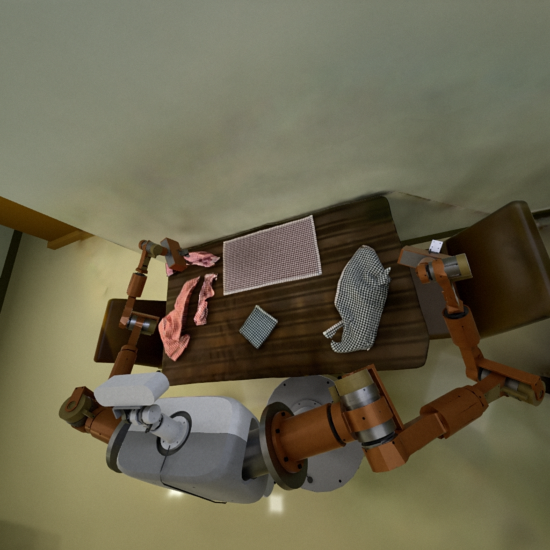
Looking through the camera, the folded checked towel near [253, 325] is about 124.2 cm away.
In the real scene, the folded checked towel near [253, 325] and the black checked towel near [366, 268] are separated by 55.8 cm, point to point.
The segment joining the spot at [134, 382] and the small red checked towel near [206, 287] has a length of 92.7 cm.
Depth comparison of the small red checked towel near [206, 287] and the black checked towel near [366, 268]: the farther is the small red checked towel.
Going straight from the spot at [483, 4] to the spot at [120, 223] covers 145.5 cm.
The estimated depth of the spot at [483, 4] from the camera is 59.2 cm.
In camera coordinates, the spot at [237, 52] has a depth of 64.9 cm.
